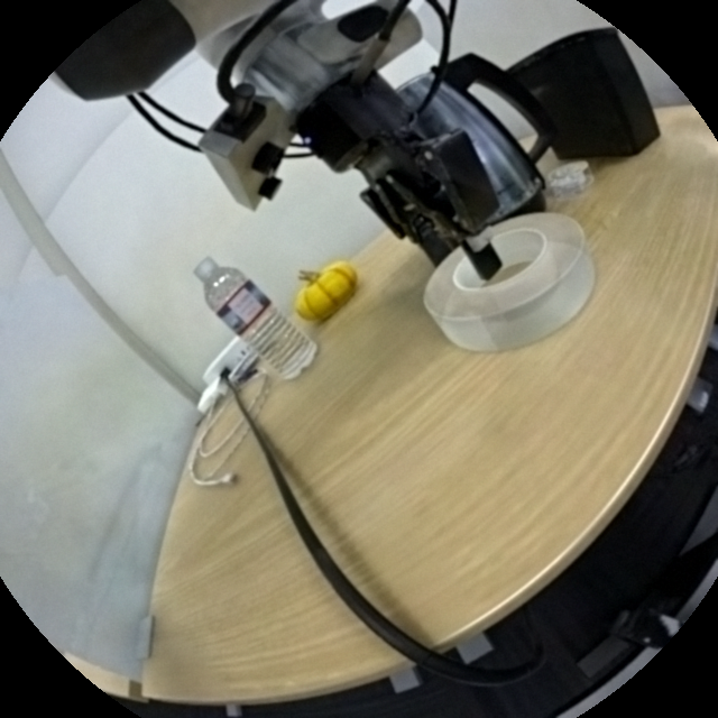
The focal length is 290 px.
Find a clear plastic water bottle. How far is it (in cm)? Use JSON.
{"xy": [275, 333], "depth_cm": 33.4}
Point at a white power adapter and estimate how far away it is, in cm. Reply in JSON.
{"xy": [220, 388], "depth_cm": 59.8}
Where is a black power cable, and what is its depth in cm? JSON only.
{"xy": [447, 668], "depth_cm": 5.8}
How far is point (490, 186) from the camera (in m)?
0.136
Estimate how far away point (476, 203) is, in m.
0.138
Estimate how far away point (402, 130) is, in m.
0.136
